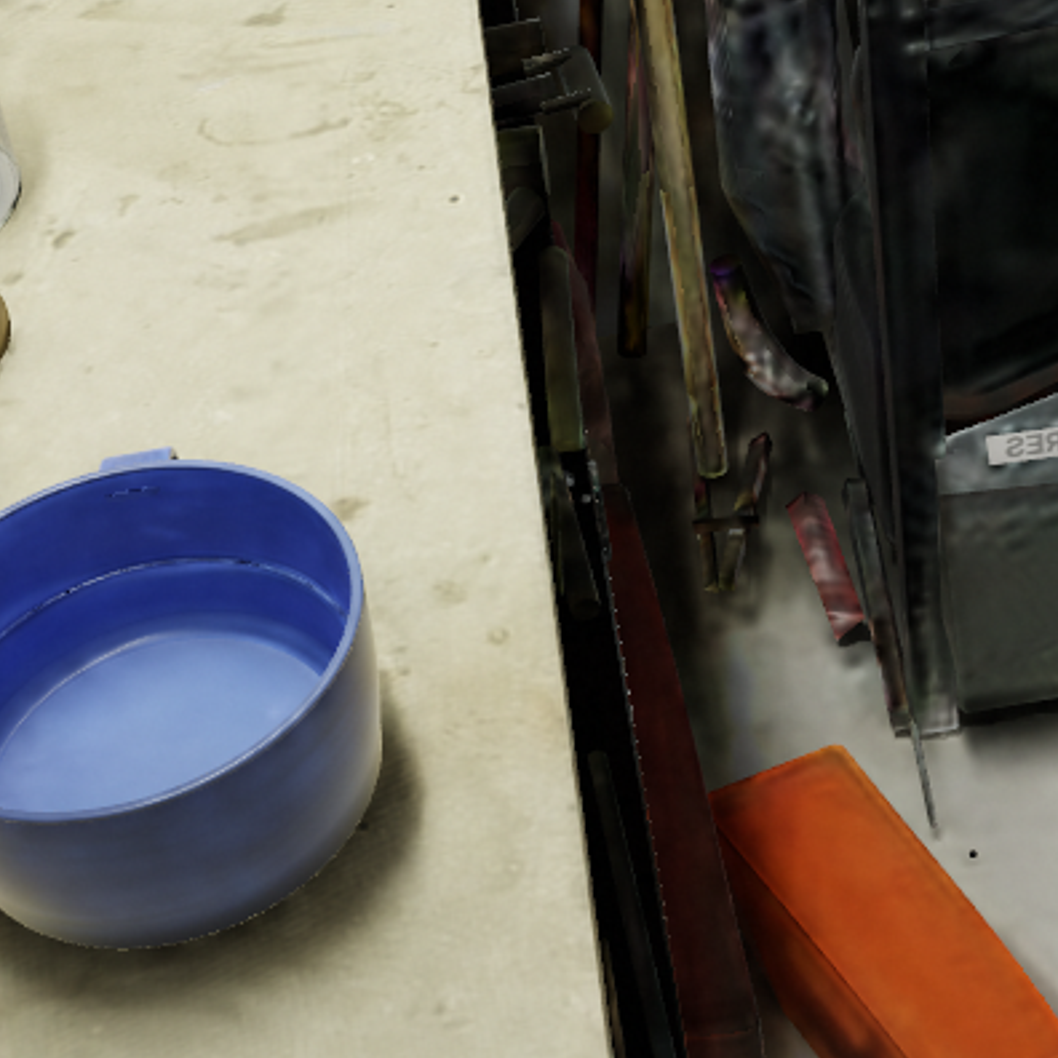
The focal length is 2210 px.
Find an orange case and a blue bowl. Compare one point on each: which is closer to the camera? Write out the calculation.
Orange case: at (840, 912), depth ≈ 144.2 cm
Blue bowl: at (161, 610), depth ≈ 52.5 cm
Depths: 52.5 < 144.2
Answer: blue bowl
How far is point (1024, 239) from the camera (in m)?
1.405
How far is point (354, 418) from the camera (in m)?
0.577
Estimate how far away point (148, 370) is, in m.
0.615
